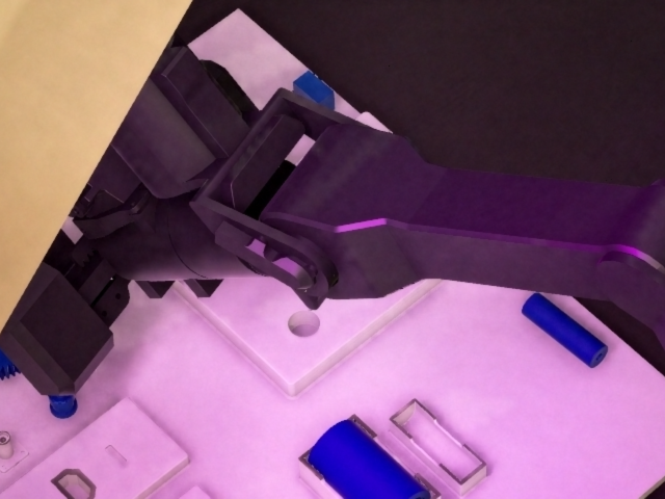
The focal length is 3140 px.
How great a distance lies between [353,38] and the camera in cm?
178.8

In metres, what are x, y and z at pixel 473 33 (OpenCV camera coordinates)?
(0.080, -0.123, 1.786)

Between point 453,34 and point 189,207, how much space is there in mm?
345

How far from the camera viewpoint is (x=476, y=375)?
1650 millimetres

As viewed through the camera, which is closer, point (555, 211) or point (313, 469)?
point (555, 211)

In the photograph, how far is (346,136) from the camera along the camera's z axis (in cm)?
143.2

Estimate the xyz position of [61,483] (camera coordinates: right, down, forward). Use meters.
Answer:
(-0.140, 0.121, 1.619)

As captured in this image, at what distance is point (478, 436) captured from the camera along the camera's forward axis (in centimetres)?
162.9

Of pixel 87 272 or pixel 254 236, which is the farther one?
pixel 87 272

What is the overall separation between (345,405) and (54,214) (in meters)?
0.680

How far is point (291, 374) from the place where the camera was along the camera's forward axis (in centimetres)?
163.9

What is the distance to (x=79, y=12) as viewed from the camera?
3.179 ft

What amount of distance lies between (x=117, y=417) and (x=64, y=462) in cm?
3.7

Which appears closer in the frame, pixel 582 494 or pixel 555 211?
pixel 555 211

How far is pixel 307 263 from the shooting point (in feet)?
4.641

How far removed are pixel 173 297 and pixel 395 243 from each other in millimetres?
313

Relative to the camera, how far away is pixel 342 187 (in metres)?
1.410

